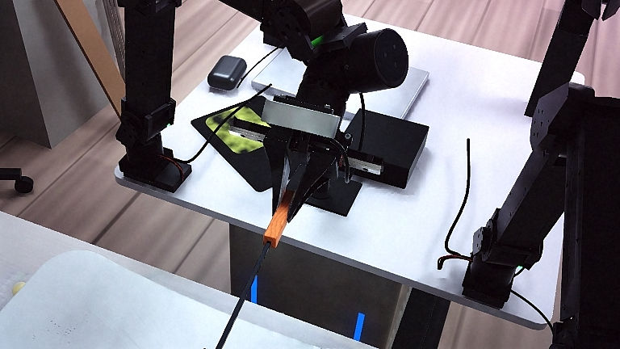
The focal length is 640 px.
**Distance from the wooden-handled utensil at pixel [278, 224] to the mouse at pixel [226, 77] in m? Answer in JSON.**
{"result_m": 0.7}

**Please compare pixel [117, 245] and the mouse at pixel [226, 77] and say which is nearer to the camera. Answer in JSON.**
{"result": "mouse at pixel [226, 77]"}

**Estimate the real-world distance between the office chair at pixel [25, 182] and pixel [68, 314]. I need it in m. Answer in JSON.**
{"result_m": 1.4}

